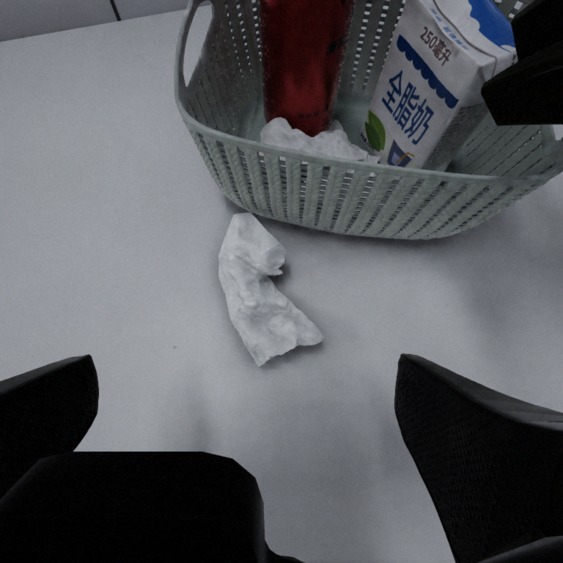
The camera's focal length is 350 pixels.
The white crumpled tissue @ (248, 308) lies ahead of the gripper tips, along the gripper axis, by 106 millimetres.
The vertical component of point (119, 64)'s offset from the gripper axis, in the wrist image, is 184 millimetres up.
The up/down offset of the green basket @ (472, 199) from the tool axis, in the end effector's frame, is 62 millimetres up.
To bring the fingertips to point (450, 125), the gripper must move 111 millimetres right, 105 millimetres up and 109 millimetres forward.
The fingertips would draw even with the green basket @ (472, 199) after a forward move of 79 millimetres.
